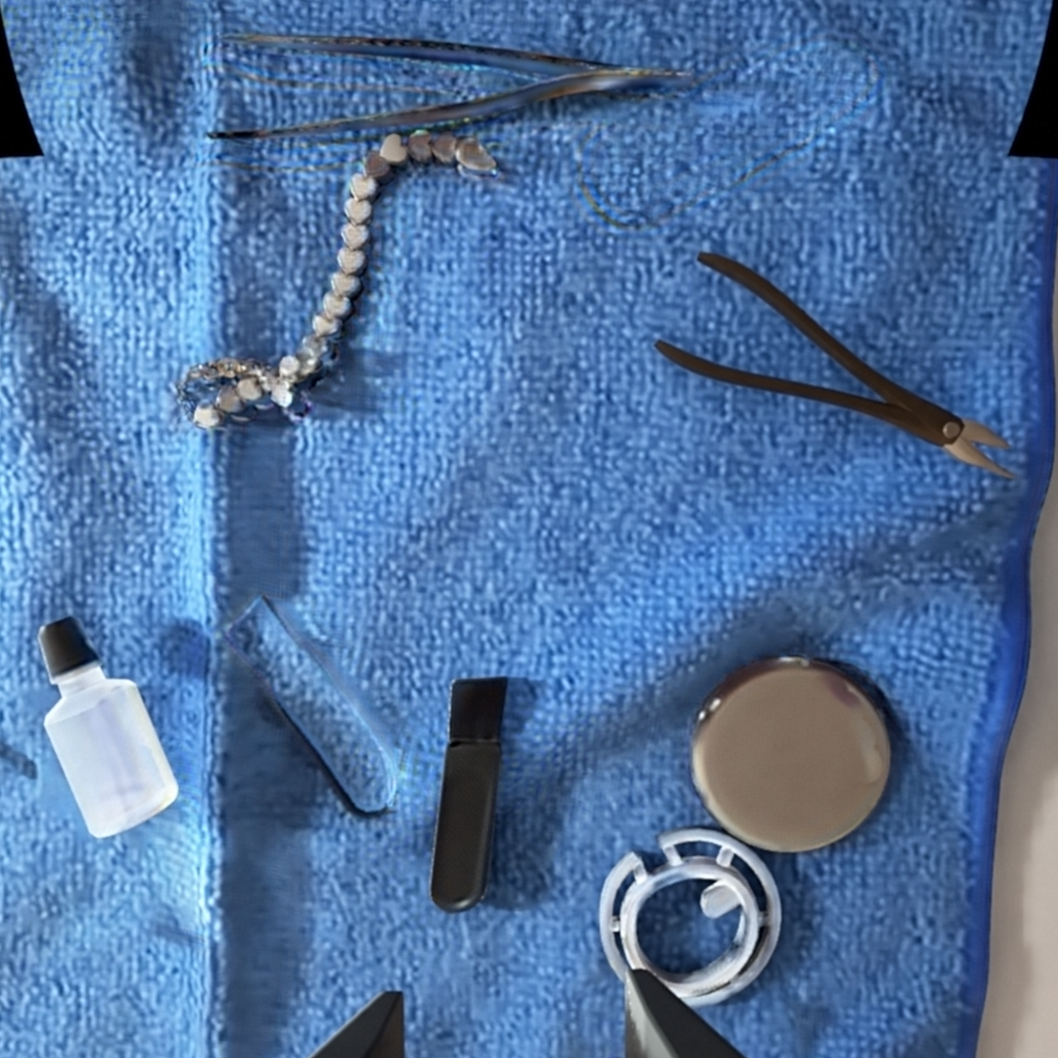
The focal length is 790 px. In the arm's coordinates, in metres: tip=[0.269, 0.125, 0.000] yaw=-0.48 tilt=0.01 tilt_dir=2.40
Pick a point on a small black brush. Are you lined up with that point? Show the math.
Small black brush: pixel (485, 715)
Spot straight below the gripper: (522, 797)
Error right in the image ≈ -0.008 m
Error up in the image ≈ 0.020 m
Image right, in the arm's axes = (cos(yaw), sin(yaw)) = (cos(-0.48), sin(-0.48)) = (0.887, -0.462)
Image up, in the arm's axes = (-sin(yaw), cos(yaw)) = (0.462, 0.887)
Move = error right × image right + error up × image up = -0.008 × (0.887, -0.462) + 0.020 × (0.462, 0.887) = (0.002, 0.021) m
Target = tip + move = (0.269, 0.125) + (0.002, 0.021) = (0.271, 0.146) m
Distance to move = √(0.002² + 0.021²) = 0.021 m
Lined up (within 0.02 m)? 0.021 ≥ 0.02, so no
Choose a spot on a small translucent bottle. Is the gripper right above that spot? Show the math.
Small translucent bottle: pixel (134, 773)
Spot straight below the gripper: (522, 797)
Error right in the image ≈ -0.075 m
Error up in the image ≈ 0.012 m
Image right, in the arm's axes = (cos(yaw), sin(yaw)) = (cos(-0.48), sin(-0.48)) = (0.887, -0.462)
Image up, in the arm's axes = (-sin(yaw), cos(yaw)) = (0.462, 0.887)
Move = error right × image right + error up × image up = -0.075 × (0.887, -0.462) + 0.012 × (0.462, 0.887) = (-0.061, 0.045) m
Target = tip + move = (0.269, 0.125) + (-0.061, 0.045) = (0.208, 0.170) m
Distance to move = √((-0.061)² + 0.045²) = 0.076 m
Lined up (within 0.02 m)? 0.076 ≥ 0.02, so no
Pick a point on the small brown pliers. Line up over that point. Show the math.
Small brown pliers: pixel (920, 411)
Spot straight below the gripper: (522, 797)
Error right in the image ≈ 0.079 m
Error up in the image ≈ 0.082 m
Image right, in the arm's axes = (cos(yaw), sin(yaw)) = (cos(-0.48), sin(-0.48)) = (0.887, -0.462)
Image up, in the arm's axes = (-sin(yaw), cos(yaw)) = (0.462, 0.887)
Move = error right × image right + error up × image up = 0.079 × (0.887, -0.462) + 0.082 × (0.462, 0.887) = (0.108, 0.036) m
Target = tip + move = (0.269, 0.125) + (0.108, 0.036) = (0.377, 0.161) m
Distance to move = √(0.108² + 0.036²) = 0.114 m
Lined up already (within 0.02 m)? 0.114 ≥ 0.02, so no
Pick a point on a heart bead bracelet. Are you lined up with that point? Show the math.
Heart bead bracelet: pixel (356, 241)
Spot straight below the gripper: (522, 797)
Error right in the image ≈ -0.033 m
Error up in the image ≈ 0.116 m
Image right, in the arm's axes = (cos(yaw), sin(yaw)) = (cos(-0.48), sin(-0.48)) = (0.887, -0.462)
Image up, in the arm's axes = (-sin(yaw), cos(yaw)) = (0.462, 0.887)
Move = error right × image right + error up × image up = -0.033 × (0.887, -0.462) + 0.116 × (0.462, 0.887) = (0.024, 0.118) m
Target = tip + move = (0.269, 0.125) + (0.024, 0.118) = (0.293, 0.243) m
Distance to move = √(0.024² + 0.118²) = 0.120 m
Lined up (within 0.02 m)? 0.120 ≥ 0.02, so no
